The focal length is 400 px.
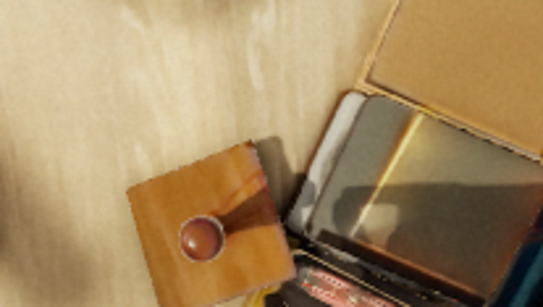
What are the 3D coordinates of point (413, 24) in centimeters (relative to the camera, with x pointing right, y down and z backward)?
(7.1, -6.4, -25.2)

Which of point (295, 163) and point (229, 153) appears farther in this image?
point (295, 163)

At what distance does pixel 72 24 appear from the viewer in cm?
24.8

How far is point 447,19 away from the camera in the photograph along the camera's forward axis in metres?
0.26

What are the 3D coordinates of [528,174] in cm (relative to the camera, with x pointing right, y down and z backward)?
(14.3, 1.7, -26.4)

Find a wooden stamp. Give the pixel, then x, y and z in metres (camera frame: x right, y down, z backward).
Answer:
(219, 261), at (-0.033, 0.064, -0.226)

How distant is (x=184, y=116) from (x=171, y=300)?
0.370 feet

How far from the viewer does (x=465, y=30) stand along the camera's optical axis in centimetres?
25.7

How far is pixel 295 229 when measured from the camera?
0.817 feet

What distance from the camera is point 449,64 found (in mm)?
254

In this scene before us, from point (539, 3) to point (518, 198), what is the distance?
4.12 inches

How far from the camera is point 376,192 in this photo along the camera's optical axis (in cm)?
24.8

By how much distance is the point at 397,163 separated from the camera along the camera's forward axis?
0.25 m

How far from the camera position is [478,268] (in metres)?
0.25

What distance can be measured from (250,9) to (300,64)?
0.146ft

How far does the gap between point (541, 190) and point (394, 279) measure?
9.6 centimetres
